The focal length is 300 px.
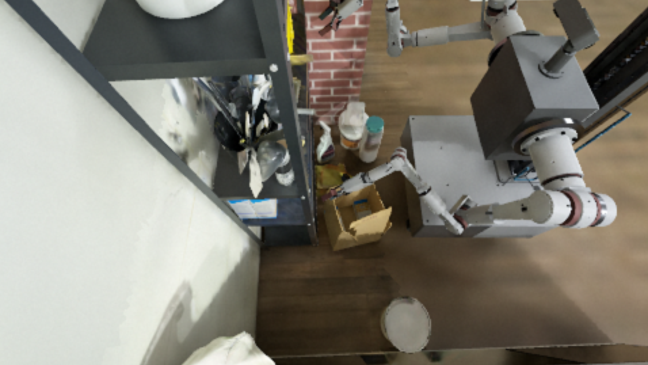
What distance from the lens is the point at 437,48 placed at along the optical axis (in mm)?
2180

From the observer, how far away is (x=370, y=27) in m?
2.28

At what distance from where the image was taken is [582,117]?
30.92 inches

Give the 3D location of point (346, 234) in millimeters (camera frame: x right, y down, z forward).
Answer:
(98, 221, 1272)

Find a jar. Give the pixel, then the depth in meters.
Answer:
(372,139), 1.551 meters

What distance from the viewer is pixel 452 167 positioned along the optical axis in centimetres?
131.7

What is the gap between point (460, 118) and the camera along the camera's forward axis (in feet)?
4.69

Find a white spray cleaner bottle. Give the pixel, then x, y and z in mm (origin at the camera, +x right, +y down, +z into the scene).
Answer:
(327,152), at (22, -169, 1680)

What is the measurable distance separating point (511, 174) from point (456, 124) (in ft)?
1.11

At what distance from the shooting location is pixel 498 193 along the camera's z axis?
1.26 m

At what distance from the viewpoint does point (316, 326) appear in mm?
1417

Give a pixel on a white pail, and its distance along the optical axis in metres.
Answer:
(404,326), 1.223 metres

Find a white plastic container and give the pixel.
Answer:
(353, 128)

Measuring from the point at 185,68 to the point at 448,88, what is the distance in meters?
1.98

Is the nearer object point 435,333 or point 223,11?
point 223,11

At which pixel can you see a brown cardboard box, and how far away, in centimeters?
[358, 234], 136.8 centimeters

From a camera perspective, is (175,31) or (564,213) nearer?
(175,31)

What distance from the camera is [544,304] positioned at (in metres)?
1.44

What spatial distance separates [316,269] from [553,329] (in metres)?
1.16

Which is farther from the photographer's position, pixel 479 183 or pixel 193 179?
pixel 479 183

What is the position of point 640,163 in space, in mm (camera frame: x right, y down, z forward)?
(1904, -114, 1750)

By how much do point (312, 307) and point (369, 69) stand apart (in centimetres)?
159.9
